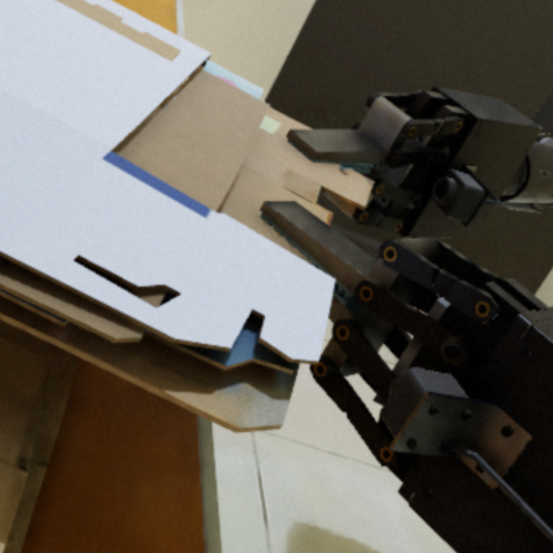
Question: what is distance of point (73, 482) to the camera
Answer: 16.6 inches

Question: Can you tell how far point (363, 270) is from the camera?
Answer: 17.2 inches

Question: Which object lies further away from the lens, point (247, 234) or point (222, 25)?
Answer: point (222, 25)

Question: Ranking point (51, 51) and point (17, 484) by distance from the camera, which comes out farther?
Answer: point (51, 51)

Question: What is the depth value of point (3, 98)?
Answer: 15.4 inches

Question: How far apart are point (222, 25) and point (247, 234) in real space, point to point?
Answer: 75.0 inches

